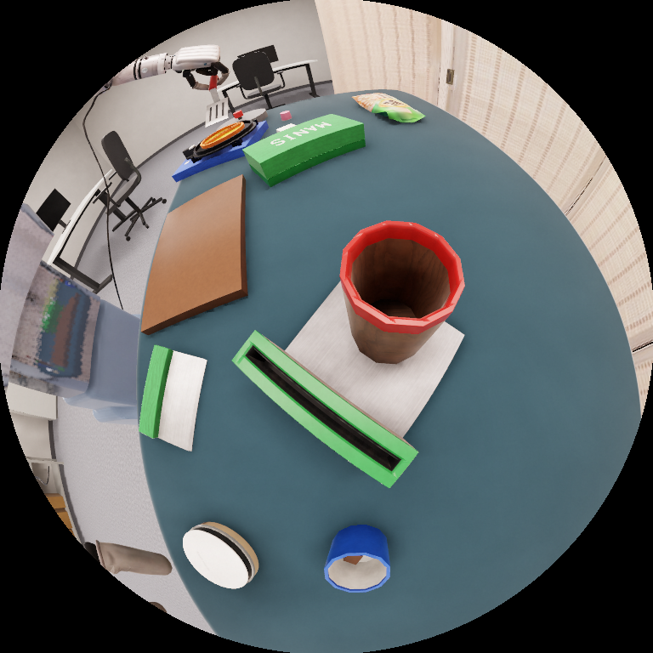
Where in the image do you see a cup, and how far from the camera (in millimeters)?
(359, 537), 110 millimeters

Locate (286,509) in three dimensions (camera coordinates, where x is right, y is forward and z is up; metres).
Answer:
(-0.034, 0.143, -0.153)

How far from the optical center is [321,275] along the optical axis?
0.210m

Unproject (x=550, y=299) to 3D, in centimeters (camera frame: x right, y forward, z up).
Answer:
(24.5, 15.9, 2.9)

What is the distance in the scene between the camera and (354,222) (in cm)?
22.7

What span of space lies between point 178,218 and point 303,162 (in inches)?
8.49

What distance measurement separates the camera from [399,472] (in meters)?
0.092

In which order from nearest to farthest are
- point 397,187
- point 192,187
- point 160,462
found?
1. point 160,462
2. point 397,187
3. point 192,187

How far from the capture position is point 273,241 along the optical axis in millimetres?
236

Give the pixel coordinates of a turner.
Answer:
[218, 115]

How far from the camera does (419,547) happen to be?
0.112 meters

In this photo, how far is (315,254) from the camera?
22.0 centimetres

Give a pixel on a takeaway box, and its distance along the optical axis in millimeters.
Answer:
(335,139), 255 millimeters

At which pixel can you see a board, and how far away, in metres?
(195,264), 0.230 metres

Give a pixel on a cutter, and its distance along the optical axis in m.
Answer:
[181,400], 0.184 m

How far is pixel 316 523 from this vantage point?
0.445 feet

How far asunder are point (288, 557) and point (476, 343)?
25.3cm

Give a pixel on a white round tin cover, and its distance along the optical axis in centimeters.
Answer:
[226,559], 10.8 centimeters

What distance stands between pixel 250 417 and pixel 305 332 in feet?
0.286

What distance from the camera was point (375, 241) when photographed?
0.373ft

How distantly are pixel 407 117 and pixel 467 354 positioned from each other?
1.562 ft

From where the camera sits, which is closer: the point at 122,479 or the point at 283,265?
the point at 283,265

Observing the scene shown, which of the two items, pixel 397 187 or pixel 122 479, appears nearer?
pixel 397 187
